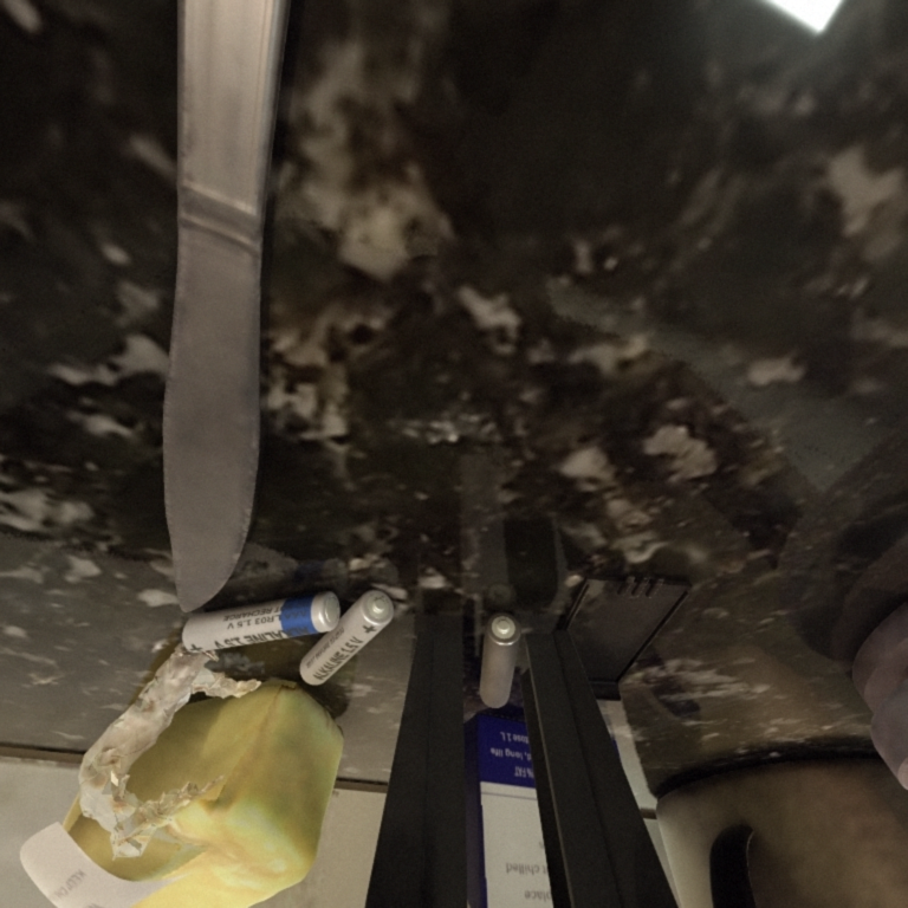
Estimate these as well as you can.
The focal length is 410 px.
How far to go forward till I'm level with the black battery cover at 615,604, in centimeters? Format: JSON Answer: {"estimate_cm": 0.7}
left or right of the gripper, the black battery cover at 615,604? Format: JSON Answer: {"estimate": "right"}
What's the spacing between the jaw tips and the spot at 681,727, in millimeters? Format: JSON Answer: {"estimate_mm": 121}
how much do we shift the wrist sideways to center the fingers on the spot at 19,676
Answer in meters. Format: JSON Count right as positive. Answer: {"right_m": -0.168}
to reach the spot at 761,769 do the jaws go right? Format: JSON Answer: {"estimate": true}
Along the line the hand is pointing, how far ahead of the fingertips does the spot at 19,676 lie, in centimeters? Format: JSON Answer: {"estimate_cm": 1.8}
